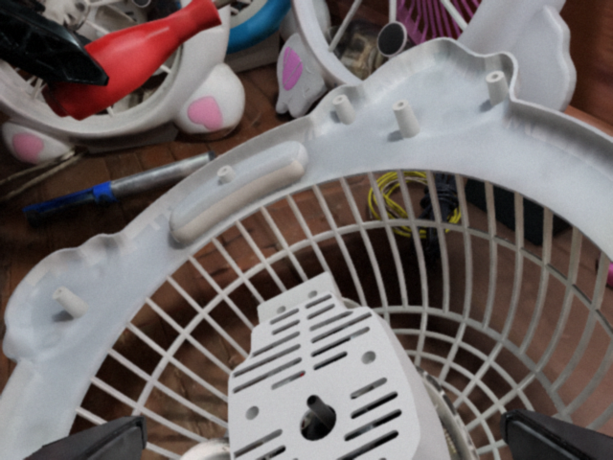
The red screwdriver located at (x=125, y=69) and the white vented motor cover located at (x=280, y=425): which one is nearer to the camera? Reply in plain English. -> The white vented motor cover, by the look of it.
The spot at pixel (x=47, y=440) and the spot at pixel (x=543, y=8): which one is nearer to the camera? Reply in plain English. -> The spot at pixel (x=47, y=440), by the look of it.
The white fan housing located at (x=391, y=119) and the spot at pixel (x=557, y=326): which one is nearer to the camera? Reply in plain English. -> The spot at pixel (x=557, y=326), by the look of it.
The spot at pixel (x=432, y=379) and the spot at pixel (x=286, y=127): which one is nearer to the camera? Reply in plain English. -> The spot at pixel (x=432, y=379), by the look of it.
The spot at pixel (x=461, y=424) and the spot at pixel (x=378, y=448): which one is nearer to the camera? Reply in plain English. -> The spot at pixel (x=378, y=448), by the look of it.
